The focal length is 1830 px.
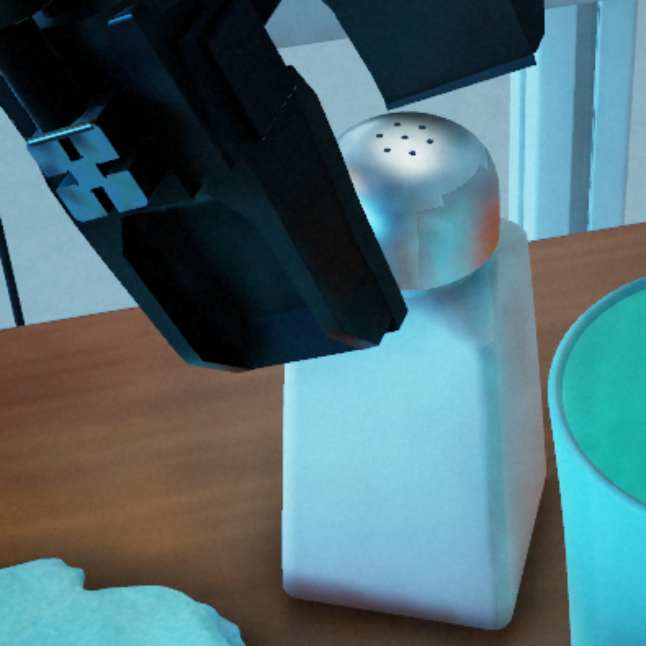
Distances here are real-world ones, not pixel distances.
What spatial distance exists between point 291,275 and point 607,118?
1.616ft

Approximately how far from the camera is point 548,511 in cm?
29.3

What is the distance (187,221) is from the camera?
213 millimetres

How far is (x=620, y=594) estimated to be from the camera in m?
0.217

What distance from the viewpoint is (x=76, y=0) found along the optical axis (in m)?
0.190

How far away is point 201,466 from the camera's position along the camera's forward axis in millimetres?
305

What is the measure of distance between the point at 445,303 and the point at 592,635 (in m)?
0.048

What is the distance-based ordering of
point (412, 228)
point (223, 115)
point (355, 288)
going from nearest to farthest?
1. point (223, 115)
2. point (355, 288)
3. point (412, 228)

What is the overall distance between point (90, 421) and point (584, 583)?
116 mm

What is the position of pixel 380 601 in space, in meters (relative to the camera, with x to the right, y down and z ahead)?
(0.009, 0.042, 0.277)

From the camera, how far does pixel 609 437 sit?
241 millimetres

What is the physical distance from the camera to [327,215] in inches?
8.21

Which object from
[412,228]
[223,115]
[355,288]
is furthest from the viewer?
[412,228]

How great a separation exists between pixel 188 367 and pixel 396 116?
9.2 centimetres

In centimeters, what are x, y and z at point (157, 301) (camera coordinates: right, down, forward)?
(-1.9, -0.2, 21.6)

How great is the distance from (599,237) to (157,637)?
0.413 ft

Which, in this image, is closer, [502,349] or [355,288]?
[355,288]

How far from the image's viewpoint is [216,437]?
310 millimetres

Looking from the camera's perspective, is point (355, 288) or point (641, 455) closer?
point (355, 288)

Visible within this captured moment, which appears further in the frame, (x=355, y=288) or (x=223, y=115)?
(x=355, y=288)

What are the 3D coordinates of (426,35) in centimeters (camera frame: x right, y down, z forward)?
(1.5, -4.1, 26.0)

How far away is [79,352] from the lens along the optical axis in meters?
0.328
